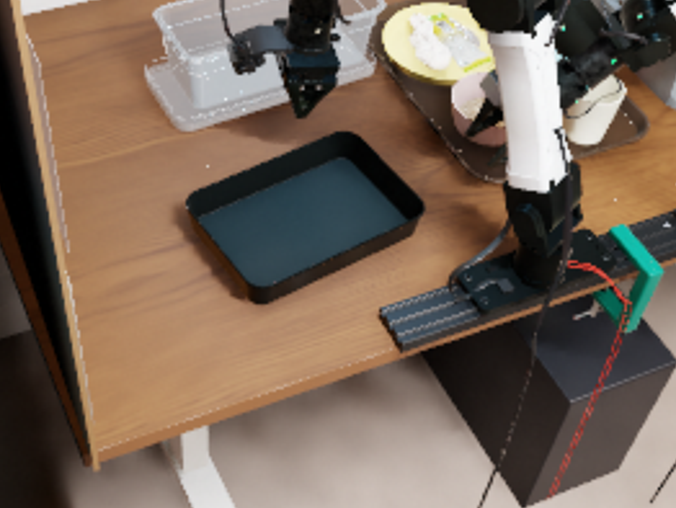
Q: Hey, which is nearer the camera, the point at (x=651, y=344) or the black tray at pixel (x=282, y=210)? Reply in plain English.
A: That's the black tray at pixel (x=282, y=210).
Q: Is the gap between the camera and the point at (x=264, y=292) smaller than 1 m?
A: No
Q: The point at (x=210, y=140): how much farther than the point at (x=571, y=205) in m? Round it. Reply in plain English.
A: 0.3 m.
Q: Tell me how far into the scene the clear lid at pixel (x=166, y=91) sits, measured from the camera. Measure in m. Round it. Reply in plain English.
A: Depth: 1.6 m.
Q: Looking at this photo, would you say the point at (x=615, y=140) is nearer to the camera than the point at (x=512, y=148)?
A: No
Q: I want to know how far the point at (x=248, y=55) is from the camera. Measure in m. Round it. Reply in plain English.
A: Somewhere near 1.4 m.
